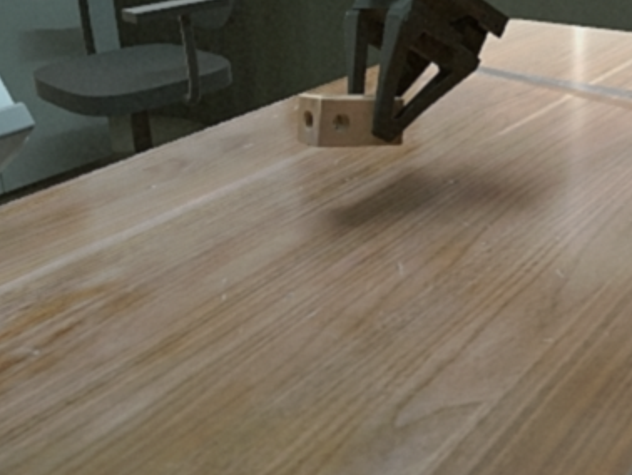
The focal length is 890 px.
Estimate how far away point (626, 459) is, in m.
0.347
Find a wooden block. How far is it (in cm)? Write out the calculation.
Position in the image: (338, 127)
Edges: (350, 95), (350, 146)
Apparent size = 146 - 95 = 51 px
Actual size ~ 3.2 cm
Depth = focal length * actual size / apparent size = 890 * 3.2 / 51 = 55.8 cm
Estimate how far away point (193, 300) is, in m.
0.475
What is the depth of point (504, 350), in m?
0.421
